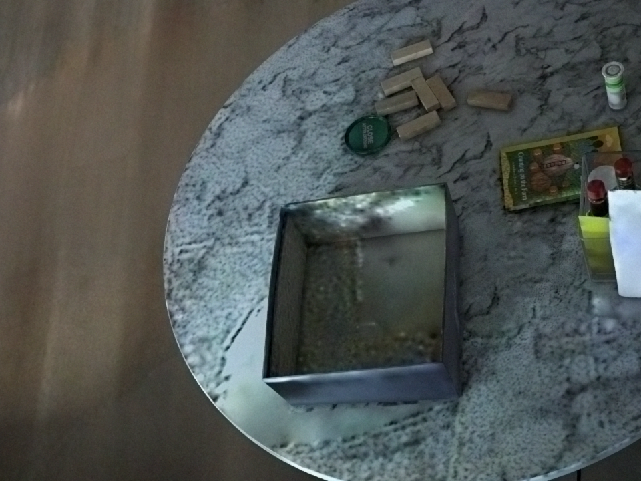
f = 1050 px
In camera coordinates, the wooden block at pixel (410, 129) has a depth of 1.81m.
The green round lid at pixel (358, 142) appears at a camera distance of 1.85m.
Of the point at (169, 280) and the point at (309, 375), the one with the larger depth is the point at (169, 280).
